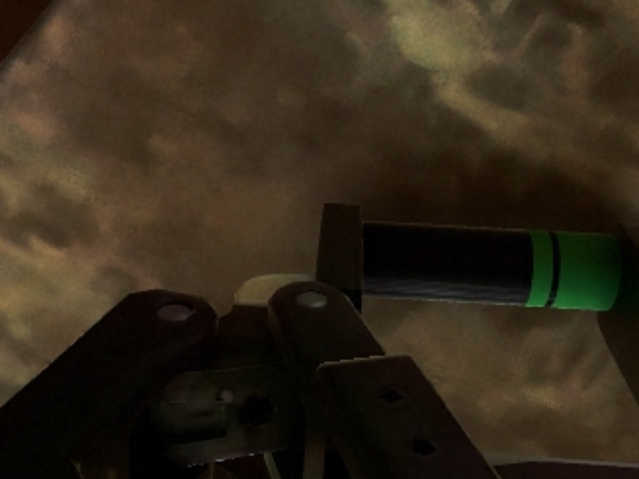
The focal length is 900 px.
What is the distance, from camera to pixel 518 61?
0.166m

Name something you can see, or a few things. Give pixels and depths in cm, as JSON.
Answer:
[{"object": "battery", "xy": [450, 270], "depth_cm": 16.1}]

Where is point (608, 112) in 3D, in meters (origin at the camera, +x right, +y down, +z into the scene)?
(0.055, -0.024, 0.169)

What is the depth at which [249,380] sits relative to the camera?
12.0cm

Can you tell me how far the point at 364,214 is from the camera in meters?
0.178

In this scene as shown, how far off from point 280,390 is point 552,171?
0.079 m

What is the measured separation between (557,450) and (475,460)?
0.120 metres

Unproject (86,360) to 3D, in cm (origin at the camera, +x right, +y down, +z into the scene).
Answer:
(-2.8, 1.4, 10.7)

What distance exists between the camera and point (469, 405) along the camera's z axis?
0.195 m

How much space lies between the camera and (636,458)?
0.652 feet

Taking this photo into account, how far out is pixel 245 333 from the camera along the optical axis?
126mm

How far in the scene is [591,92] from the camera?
167mm

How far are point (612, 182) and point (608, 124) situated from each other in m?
0.012

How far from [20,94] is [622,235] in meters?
0.115

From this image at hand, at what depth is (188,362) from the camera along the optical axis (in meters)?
0.114
